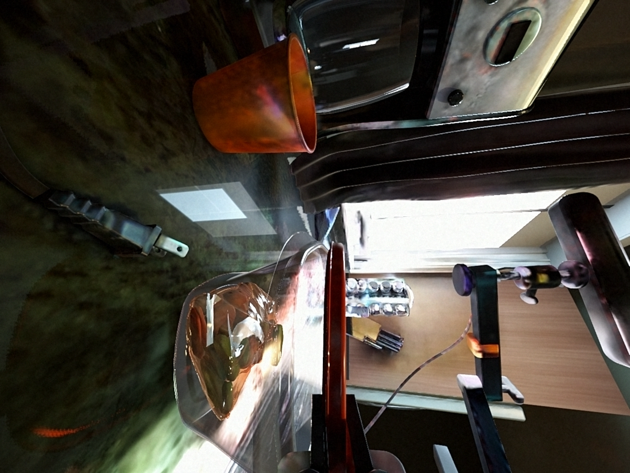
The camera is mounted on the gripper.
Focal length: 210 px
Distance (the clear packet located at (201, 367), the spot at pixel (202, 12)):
271 mm.
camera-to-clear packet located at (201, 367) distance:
127 mm.
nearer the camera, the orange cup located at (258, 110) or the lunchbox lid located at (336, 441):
The lunchbox lid.
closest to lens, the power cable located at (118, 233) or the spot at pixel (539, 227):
The power cable located at (118, 233).
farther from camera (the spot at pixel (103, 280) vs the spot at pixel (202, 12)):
The spot at pixel (202, 12).
